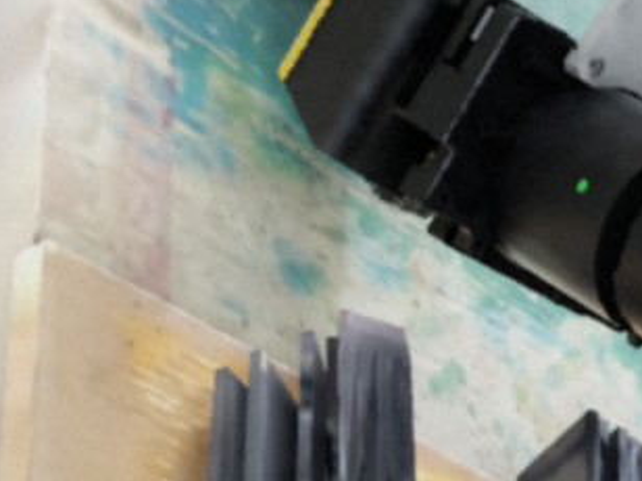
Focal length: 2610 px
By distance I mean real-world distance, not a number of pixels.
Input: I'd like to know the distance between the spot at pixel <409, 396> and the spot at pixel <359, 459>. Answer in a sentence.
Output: Taking depth into account, the spot at pixel <409, 396> and the spot at pixel <359, 459> are 1.3 inches apart.
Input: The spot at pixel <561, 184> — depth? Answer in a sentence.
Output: In this image, the depth of the spot at pixel <561, 184> is roughly 27.5 inches.
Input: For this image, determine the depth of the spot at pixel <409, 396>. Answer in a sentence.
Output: Along the camera's viewing axis, the spot at pixel <409, 396> is 29.1 inches out.
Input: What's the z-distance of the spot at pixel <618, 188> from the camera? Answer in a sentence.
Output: The depth of the spot at pixel <618, 188> is 26.9 inches.
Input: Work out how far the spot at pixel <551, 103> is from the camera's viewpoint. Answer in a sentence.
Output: Seen from the camera, the spot at pixel <551, 103> lies at a depth of 28.3 inches.
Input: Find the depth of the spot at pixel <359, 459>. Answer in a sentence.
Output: From the viewpoint of this photo, the spot at pixel <359, 459> is 28.2 inches away.
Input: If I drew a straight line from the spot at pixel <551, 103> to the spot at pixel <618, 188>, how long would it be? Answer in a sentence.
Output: The spot at pixel <618, 188> lies at a distance from the spot at pixel <551, 103> of about 1.8 inches.
